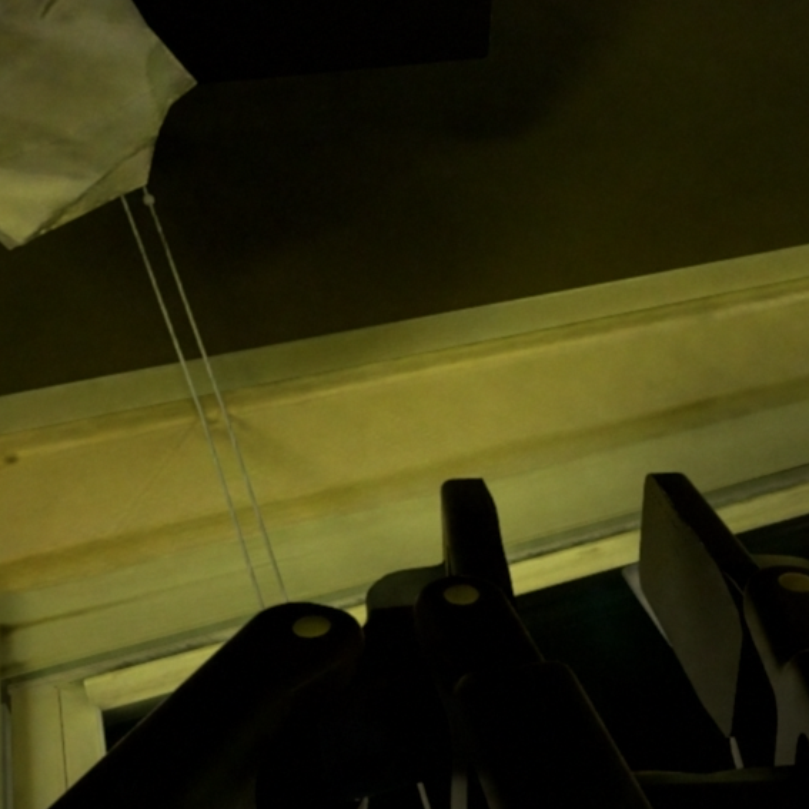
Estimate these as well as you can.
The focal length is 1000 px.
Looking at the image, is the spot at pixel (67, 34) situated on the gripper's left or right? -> left
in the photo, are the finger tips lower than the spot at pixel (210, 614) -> no
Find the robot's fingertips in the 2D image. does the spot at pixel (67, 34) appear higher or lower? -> higher
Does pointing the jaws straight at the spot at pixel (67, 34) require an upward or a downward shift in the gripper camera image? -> up
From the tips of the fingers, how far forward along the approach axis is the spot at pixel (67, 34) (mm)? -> 232
